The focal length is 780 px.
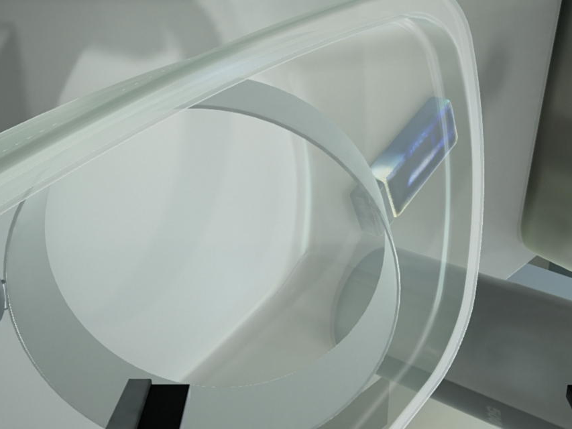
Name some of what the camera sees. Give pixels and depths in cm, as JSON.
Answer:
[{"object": "flat-banded ring", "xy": [283, 408], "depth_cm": 23.5}]

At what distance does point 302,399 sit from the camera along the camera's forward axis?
234 millimetres

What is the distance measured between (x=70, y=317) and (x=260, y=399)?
0.209 feet

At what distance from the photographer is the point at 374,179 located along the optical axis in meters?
0.220

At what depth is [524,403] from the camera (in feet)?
1.013

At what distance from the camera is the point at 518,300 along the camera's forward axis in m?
0.327

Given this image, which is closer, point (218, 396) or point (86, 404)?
point (86, 404)

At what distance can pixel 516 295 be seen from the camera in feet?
1.084

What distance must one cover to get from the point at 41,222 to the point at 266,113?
8.1cm

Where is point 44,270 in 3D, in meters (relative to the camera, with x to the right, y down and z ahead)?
(-0.071, 0.016, 0.232)

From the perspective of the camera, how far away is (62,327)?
0.765 ft

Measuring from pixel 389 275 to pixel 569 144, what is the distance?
29.9cm

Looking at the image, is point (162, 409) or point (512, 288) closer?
point (162, 409)

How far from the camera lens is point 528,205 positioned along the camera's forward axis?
50.3cm

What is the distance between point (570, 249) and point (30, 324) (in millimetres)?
365

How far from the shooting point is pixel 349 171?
0.622ft

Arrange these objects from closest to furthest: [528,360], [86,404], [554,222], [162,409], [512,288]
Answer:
1. [162,409]
2. [86,404]
3. [528,360]
4. [512,288]
5. [554,222]

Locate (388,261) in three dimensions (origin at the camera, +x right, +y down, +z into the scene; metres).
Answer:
(0.029, 0.013, 0.222)
